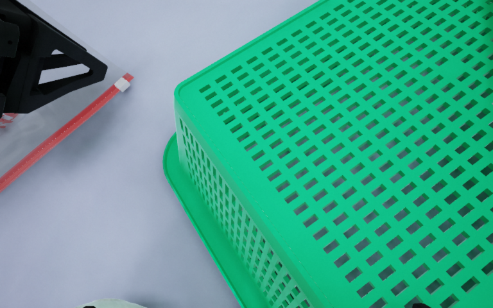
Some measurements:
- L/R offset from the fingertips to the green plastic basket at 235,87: 1.0 cm left
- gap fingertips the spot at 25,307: 23.4 cm
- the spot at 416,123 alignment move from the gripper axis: 8.6 cm right, 4.4 cm up
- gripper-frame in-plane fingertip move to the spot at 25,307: 17.3 cm left, 10.8 cm down
